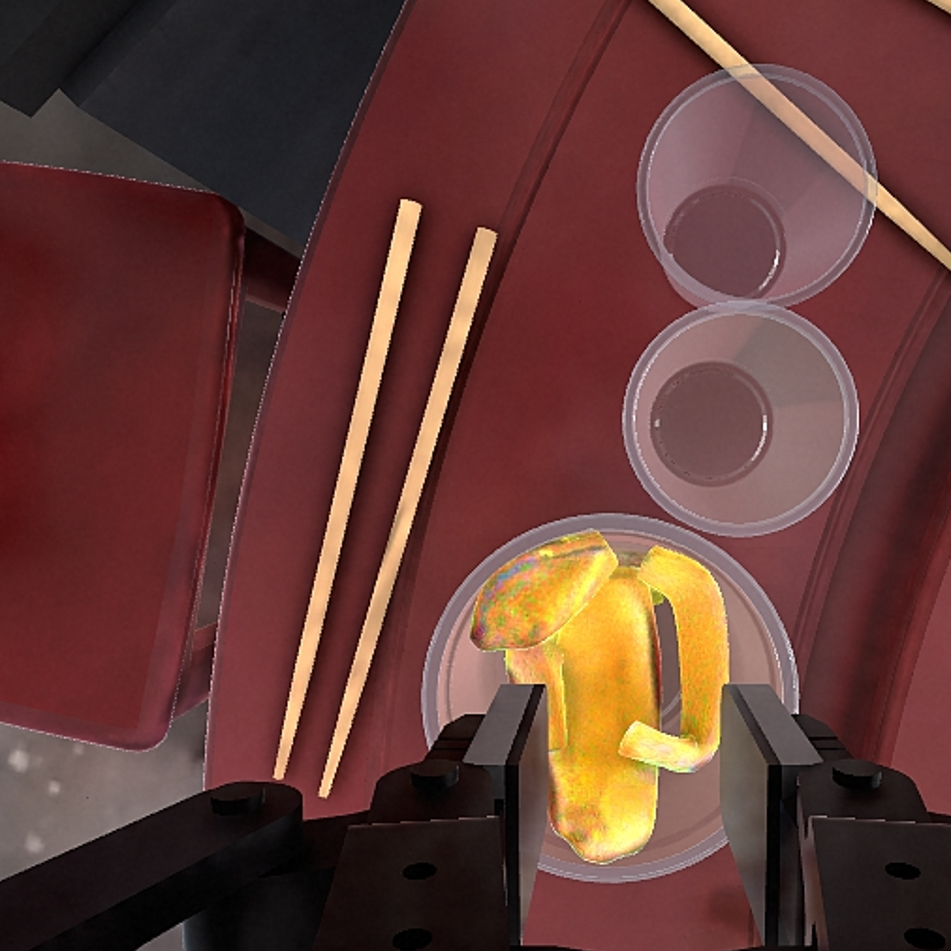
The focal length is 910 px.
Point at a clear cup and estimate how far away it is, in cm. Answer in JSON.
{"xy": [750, 455], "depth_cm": 34.4}
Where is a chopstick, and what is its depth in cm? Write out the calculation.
Location: (299, 690)
Endpoints: (280, 779), (411, 201)
Apparent size = √((411 - 280)² + (779 - 201)²) = 593 px
Physical size ≈ 22.5 cm
Depth = focal length × physical size / apparent size = 910 × 22.5 / 593 = 34.5 cm
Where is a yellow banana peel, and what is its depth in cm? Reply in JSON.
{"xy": [576, 641], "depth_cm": 32.7}
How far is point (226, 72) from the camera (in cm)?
38.9
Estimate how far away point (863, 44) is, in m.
0.333
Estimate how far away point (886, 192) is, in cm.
33.3
